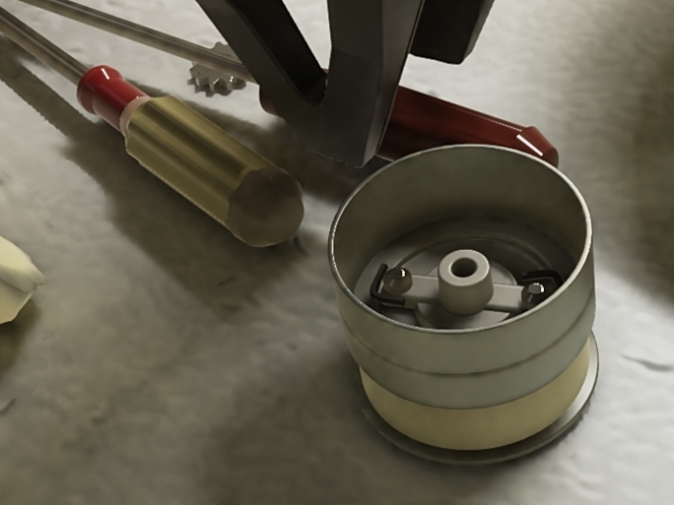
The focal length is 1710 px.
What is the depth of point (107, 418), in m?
0.28
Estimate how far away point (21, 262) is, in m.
0.30
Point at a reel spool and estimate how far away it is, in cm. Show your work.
Position in the image: (515, 303)
Endpoints: (441, 146), (503, 460)
Size in pixels = sqrt((503 - 441)^2 + (460 - 146)^2) = 320 px
Real size ≈ 5.0 cm
Depth = focal length * real size / size in pixels = 1710 * 5.0 / 320 = 26.7 cm
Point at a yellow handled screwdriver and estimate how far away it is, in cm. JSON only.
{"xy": [214, 163], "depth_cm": 29.9}
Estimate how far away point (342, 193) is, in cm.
31.1
